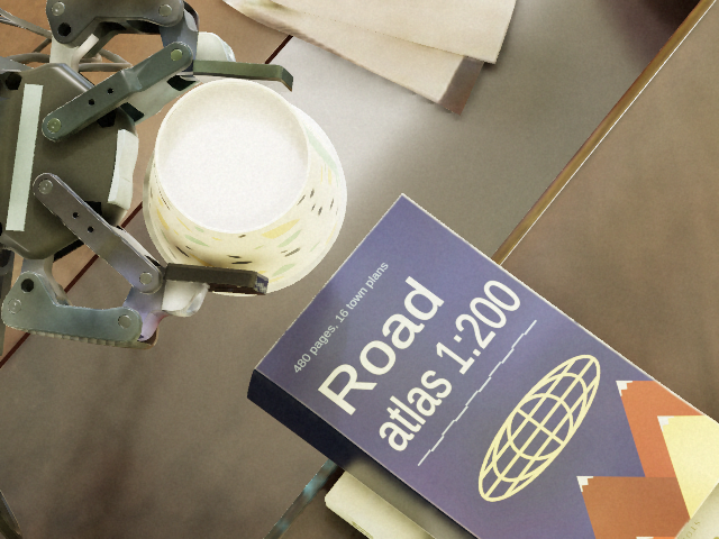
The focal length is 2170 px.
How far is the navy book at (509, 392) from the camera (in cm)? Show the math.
True size ≈ 11.5 cm
Edge pixels: (415, 523), (566, 315)
Size in the image = √((566 - 415)² + (523 - 315)²) = 257 px
Distance = focal length × true size / size in the image = 2170 × 11.5 / 257 = 97.1 cm
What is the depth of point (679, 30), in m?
1.091
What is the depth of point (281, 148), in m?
0.837
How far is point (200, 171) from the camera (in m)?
0.835
